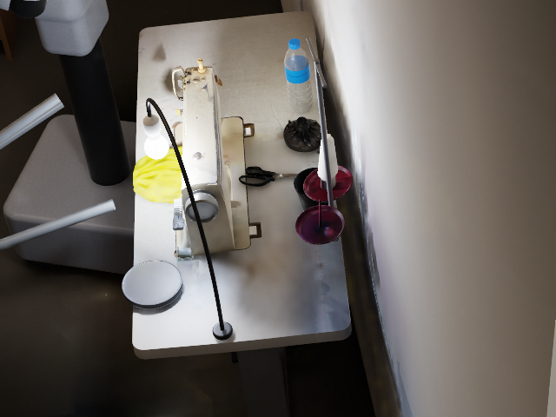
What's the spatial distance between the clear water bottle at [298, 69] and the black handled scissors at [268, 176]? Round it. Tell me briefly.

~0.3 m

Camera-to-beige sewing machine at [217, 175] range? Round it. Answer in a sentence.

The camera is 3.6 m from the beige sewing machine at [217, 175].

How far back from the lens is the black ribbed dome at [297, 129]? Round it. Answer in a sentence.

The depth is 3.9 m.

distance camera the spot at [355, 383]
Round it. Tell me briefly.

Roughly 4.3 m.

